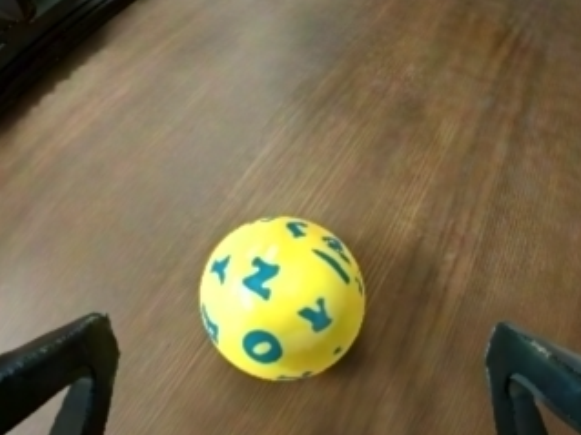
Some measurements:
Question: What is the depth value of the yellow ball at (297, 286) in inches? Answer in a sentence.
Answer: That's 5.3 inches.

Question: delta depth the spot at pixel (407, 75) vs the spot at pixel (115, 426) in inches? Tell me briefly.
Answer: Approximately 4.0 inches.

Question: From where this photo was taken, how far away is the spot at pixel (417, 170) in inches? Answer in a sentence.
Answer: That's 9.0 inches.

Question: closer one? the spot at pixel (124, 73) / the spot at pixel (334, 250)
Tell me briefly.
Answer: The spot at pixel (334, 250), it seems.

Question: What's the z-distance of the spot at pixel (479, 99) from the camera in inches? Tell me briefly.
Answer: Close to 10.0 inches.

Question: Find the distance between the spot at pixel (155, 301) and the camera. In inches, please. Answer in a sentence.
Answer: I'd say 7.8 inches.

Question: Using depth, how far is the spot at pixel (334, 250) from the yellow ball at (297, 286) in inches? Tell me briefly.
Answer: 0.9 inches

